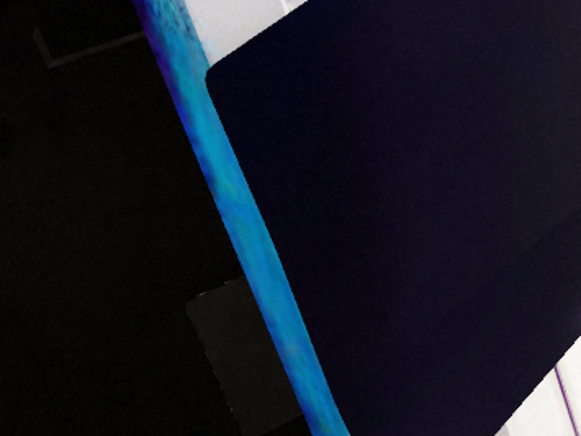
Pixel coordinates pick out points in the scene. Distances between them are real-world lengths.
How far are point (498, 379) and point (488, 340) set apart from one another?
1.9cm

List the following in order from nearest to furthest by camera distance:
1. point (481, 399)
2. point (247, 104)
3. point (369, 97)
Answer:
point (247, 104) → point (369, 97) → point (481, 399)

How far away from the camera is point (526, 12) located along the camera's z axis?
293mm

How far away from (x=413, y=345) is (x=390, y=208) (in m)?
0.06

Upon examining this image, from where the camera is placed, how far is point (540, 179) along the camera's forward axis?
0.30 metres

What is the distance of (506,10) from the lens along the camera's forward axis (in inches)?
11.25

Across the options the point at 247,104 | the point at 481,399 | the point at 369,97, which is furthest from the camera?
the point at 481,399

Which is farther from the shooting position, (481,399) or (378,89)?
(481,399)

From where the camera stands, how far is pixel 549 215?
12.23 inches

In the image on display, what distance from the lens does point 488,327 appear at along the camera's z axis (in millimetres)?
288

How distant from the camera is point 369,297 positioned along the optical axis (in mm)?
248

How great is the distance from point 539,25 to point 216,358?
779mm

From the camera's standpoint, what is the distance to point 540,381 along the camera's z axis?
0.996 ft

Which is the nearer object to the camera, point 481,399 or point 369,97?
point 369,97

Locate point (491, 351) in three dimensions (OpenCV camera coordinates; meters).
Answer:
(0.091, 0.061, 0.288)

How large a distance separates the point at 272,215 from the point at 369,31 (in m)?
0.08

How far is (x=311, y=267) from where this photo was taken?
0.23 meters

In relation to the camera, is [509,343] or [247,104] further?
[509,343]

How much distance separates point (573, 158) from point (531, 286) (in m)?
0.07

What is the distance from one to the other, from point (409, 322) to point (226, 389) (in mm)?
772

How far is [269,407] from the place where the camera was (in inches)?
39.62

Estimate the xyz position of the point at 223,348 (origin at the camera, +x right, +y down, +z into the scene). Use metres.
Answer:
(-0.108, 0.210, 0.979)

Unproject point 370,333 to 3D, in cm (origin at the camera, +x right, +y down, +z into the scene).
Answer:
(3.2, 4.7, 25.0)
